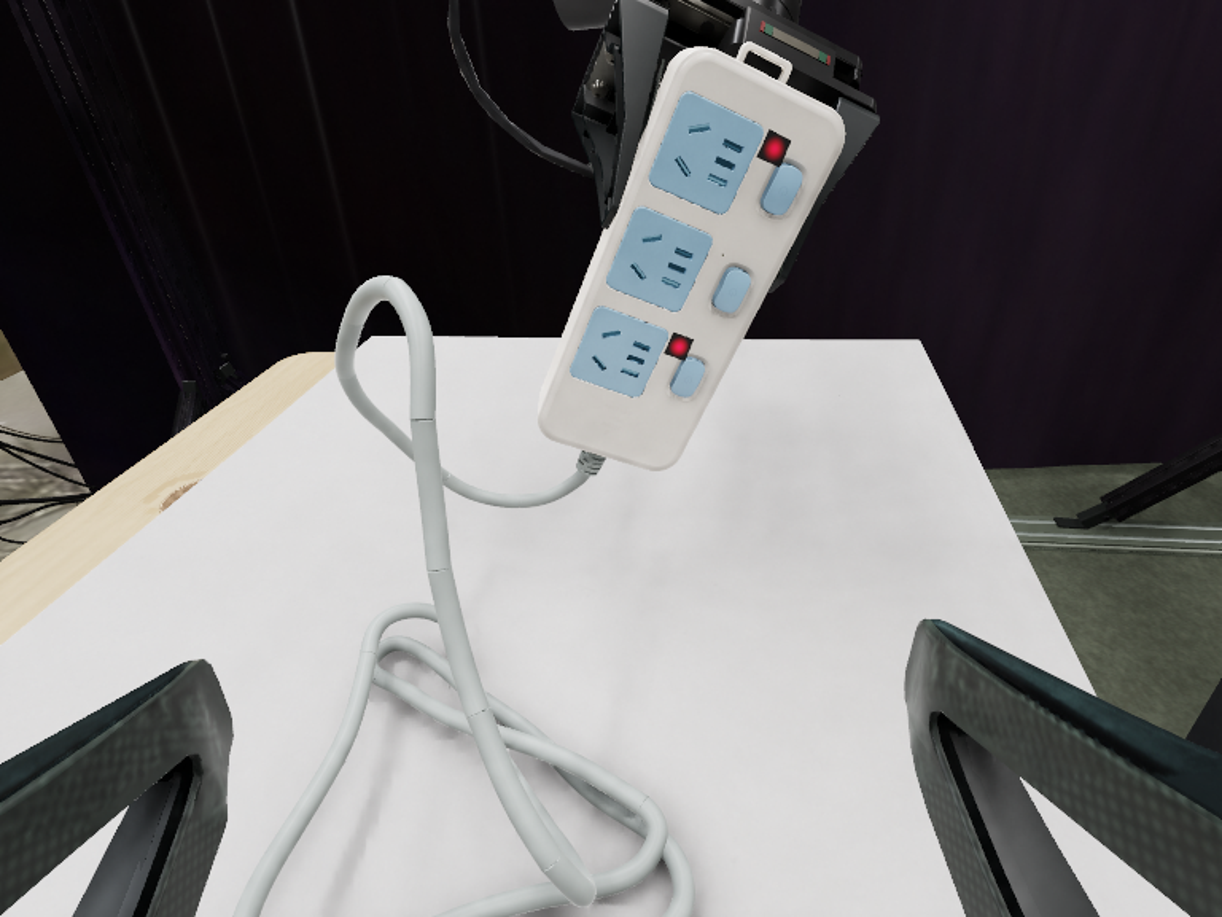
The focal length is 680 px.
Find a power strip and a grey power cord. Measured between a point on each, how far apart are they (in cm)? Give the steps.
Power strip: at (735, 163), depth: about 25.5 cm
Grey power cord: at (643, 814), depth: about 23.1 cm
Gap in the image plane: about 23.4 cm
Depth gap = 25.5 - 23.1 = 2.4 cm
Total distance = sqrt(gap in the image plane^2 + depth gap^2) = sqrt(23.4^2 + 2.4^2) = 23.5 cm
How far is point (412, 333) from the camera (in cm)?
18.7
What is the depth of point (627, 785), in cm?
23.8
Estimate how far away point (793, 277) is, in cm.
130.4
